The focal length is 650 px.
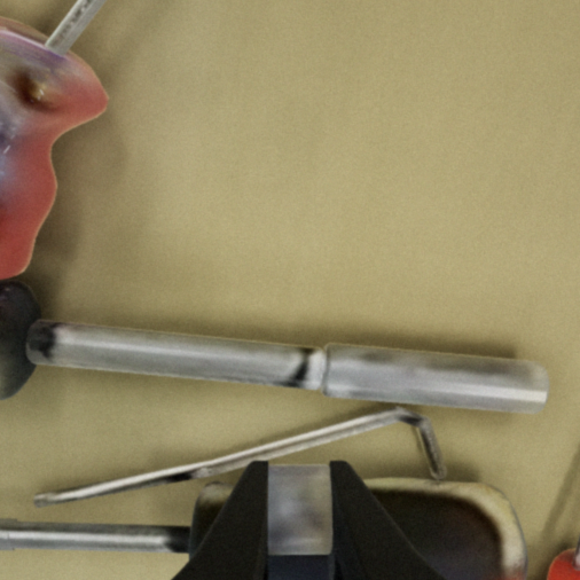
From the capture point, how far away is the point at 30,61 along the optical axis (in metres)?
0.100

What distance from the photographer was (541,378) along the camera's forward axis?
0.457 feet

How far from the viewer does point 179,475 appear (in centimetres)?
16.1

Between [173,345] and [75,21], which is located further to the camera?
[173,345]

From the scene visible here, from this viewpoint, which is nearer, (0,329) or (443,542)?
(0,329)

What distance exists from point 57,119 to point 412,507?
0.110 meters

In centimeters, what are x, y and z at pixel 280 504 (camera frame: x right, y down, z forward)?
(-0.2, 3.4, 10.2)

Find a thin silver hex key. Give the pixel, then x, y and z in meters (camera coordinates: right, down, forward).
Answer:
(303, 441), at (0.003, 0.037, 0.157)

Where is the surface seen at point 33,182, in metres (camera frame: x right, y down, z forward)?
(-0.045, -0.019, 0.113)

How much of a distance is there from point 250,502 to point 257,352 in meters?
0.047

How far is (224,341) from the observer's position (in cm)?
13.5

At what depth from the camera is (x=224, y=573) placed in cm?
7.2

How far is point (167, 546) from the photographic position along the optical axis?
15.3cm

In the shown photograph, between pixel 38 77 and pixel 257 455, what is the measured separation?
0.323 feet

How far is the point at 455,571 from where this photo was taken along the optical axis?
14.1 cm

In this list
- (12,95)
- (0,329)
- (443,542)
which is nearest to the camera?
(12,95)

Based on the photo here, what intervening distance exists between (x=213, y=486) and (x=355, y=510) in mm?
74

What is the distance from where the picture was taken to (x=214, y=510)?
5.82 inches
